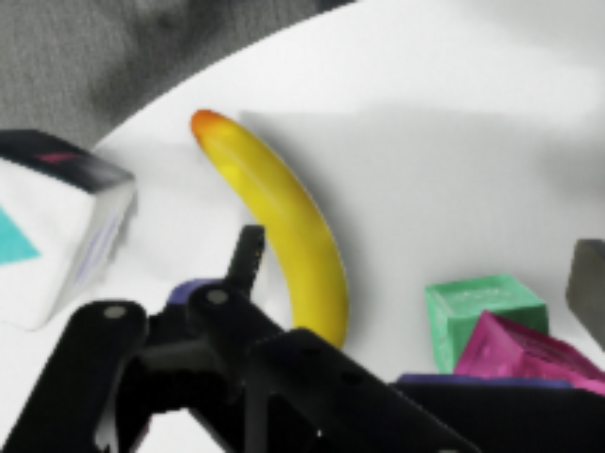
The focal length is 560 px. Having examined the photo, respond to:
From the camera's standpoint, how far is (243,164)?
0.307m

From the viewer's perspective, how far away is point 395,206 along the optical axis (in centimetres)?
34.6

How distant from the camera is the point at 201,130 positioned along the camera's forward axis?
307 mm

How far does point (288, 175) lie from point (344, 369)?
234mm

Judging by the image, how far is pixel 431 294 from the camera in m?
0.341

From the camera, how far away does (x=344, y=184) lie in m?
0.343

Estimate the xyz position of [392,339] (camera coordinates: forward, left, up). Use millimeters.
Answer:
(366, -58, -68)

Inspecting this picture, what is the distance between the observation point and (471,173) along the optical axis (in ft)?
1.119

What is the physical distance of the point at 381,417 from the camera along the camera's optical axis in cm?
7.9

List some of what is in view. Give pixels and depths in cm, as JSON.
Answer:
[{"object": "green block", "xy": [502, 294], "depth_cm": 33.2}, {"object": "yellow banana", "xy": [260, 187], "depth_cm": 30.9}]

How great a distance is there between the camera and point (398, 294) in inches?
14.13

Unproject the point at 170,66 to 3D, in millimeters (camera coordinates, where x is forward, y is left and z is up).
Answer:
(1038, 253, 316)

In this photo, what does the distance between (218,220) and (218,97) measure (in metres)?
0.077
